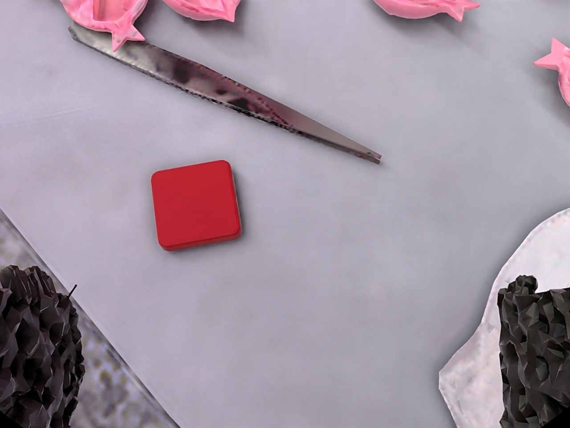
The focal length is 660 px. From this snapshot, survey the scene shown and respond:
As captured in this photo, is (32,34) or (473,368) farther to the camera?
(32,34)

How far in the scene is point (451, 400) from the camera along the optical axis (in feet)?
0.589

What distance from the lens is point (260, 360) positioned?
0.192 metres

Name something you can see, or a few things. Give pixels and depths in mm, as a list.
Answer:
- metal tweezers [252,104]: 215 mm
- red square block [203,199]: 202 mm

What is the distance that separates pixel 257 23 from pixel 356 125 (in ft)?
0.172

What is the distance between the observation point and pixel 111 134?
0.718ft

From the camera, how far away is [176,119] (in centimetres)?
22.0

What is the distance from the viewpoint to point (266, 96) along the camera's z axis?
0.215m

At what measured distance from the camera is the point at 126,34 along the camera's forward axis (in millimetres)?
220

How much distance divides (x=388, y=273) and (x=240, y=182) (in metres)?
0.055

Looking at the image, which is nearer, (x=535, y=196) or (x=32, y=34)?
(x=535, y=196)

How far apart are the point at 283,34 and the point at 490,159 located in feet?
0.269

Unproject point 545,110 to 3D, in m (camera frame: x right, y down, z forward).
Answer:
(0.085, -0.034, 0.216)

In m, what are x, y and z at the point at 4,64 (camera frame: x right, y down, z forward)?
(-0.098, -0.052, 0.230)

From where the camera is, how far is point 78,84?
0.226 meters

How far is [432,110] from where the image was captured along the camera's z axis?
0.218 metres

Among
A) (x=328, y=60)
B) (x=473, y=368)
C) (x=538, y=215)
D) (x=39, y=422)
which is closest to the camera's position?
(x=39, y=422)

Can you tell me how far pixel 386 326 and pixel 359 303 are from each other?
10 mm
